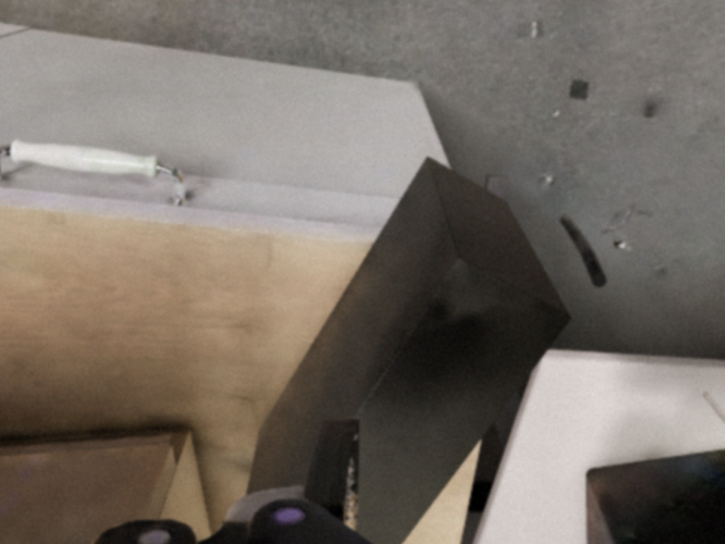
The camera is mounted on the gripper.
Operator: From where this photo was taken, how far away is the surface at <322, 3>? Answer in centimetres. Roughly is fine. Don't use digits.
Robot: One hundred twenty-five centimetres.
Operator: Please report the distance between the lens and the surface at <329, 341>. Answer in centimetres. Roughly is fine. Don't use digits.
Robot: Forty-six centimetres.
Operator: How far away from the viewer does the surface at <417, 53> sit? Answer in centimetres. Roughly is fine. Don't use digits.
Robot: One hundred twenty-eight centimetres.
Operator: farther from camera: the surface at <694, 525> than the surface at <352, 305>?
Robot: Yes.
